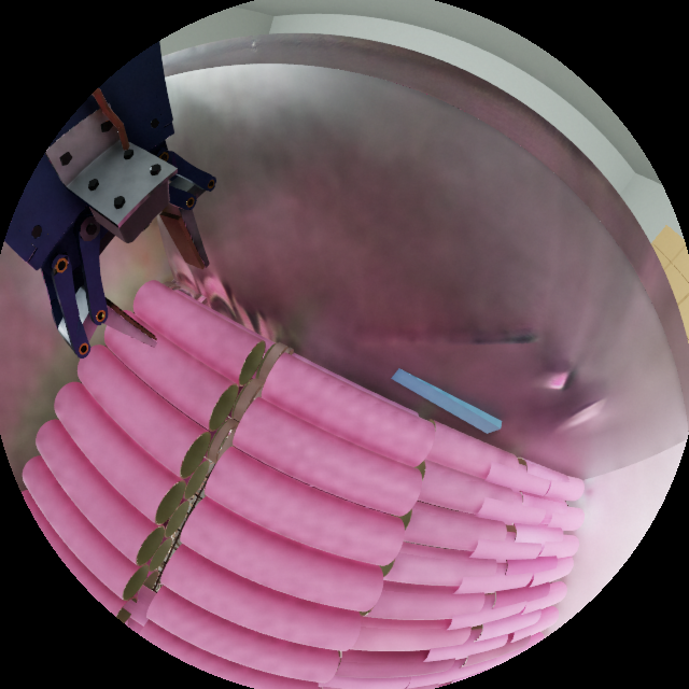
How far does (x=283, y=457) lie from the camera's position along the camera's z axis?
0.18 meters

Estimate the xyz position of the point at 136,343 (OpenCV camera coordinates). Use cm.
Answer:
(-20.7, -0.1, 18.2)

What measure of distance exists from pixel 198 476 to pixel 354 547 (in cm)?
18.8

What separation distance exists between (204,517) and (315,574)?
0.322 feet

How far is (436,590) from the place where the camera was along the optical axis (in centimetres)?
17.1

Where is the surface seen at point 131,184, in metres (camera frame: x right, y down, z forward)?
(-0.065, -0.049, 0.043)

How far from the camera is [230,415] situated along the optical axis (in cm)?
23.7

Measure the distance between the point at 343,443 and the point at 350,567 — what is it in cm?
11.7

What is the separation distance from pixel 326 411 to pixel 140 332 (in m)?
0.16

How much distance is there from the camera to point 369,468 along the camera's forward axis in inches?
7.44

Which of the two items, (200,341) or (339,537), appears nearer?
(339,537)

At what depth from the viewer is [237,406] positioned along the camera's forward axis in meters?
0.23

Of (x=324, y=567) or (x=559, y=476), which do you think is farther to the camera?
(x=559, y=476)

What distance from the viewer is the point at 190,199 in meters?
0.10

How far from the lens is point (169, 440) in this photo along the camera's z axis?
15.3 cm

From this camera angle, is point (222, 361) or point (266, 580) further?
point (222, 361)

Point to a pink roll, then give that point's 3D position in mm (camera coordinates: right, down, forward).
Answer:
(281,554), at (-49, 163, 136)

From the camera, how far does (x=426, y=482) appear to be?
23.5 centimetres
